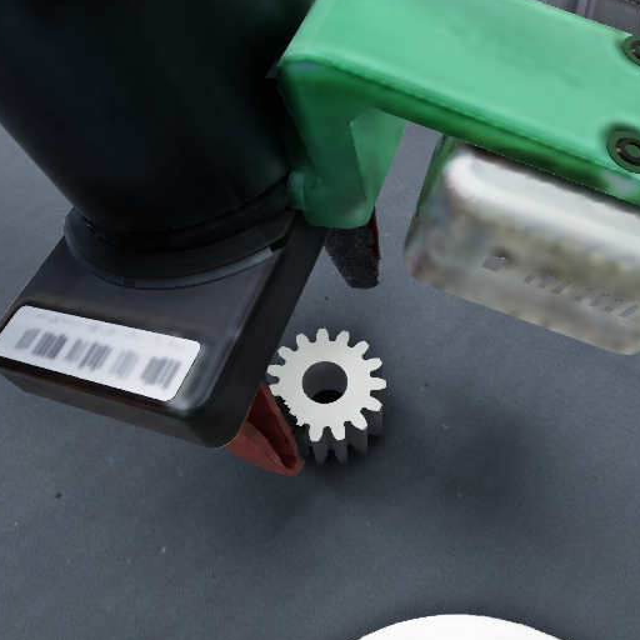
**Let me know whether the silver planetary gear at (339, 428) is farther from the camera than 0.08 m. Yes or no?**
yes

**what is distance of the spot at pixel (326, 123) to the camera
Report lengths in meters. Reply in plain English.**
About 0.078 m from the camera.

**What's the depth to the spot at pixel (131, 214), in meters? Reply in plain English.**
0.090 m.

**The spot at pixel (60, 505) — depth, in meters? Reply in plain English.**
I'd estimate 0.206 m.

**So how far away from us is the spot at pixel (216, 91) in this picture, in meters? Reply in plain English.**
Estimated at 0.076 m.

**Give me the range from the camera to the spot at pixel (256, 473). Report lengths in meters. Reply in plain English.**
Close to 0.207 m.

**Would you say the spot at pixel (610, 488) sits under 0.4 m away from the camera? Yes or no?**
yes

